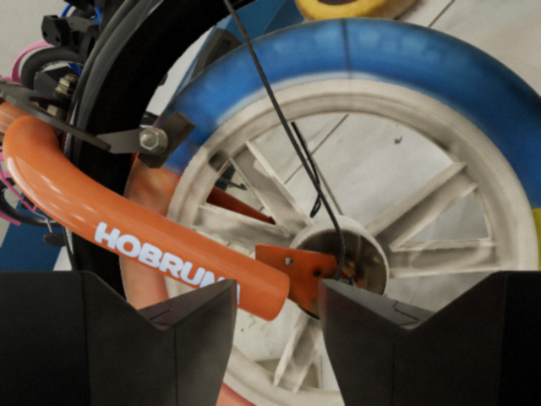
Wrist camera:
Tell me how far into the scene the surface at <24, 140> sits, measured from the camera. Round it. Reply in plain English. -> Measured from the camera, the surface at <24, 140> is 14 cm away.
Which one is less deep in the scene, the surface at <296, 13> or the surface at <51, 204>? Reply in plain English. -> Of the surface at <296, 13> and the surface at <51, 204>, the one in front from the camera's view is the surface at <51, 204>.
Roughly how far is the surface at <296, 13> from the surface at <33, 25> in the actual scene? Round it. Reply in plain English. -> Going straight from the surface at <296, 13> to the surface at <33, 25> covers 127 cm.
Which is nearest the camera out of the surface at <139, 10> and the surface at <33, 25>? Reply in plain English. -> Comparing the surface at <139, 10> with the surface at <33, 25>, the nearer to the camera is the surface at <139, 10>.
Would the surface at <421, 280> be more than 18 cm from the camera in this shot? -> yes
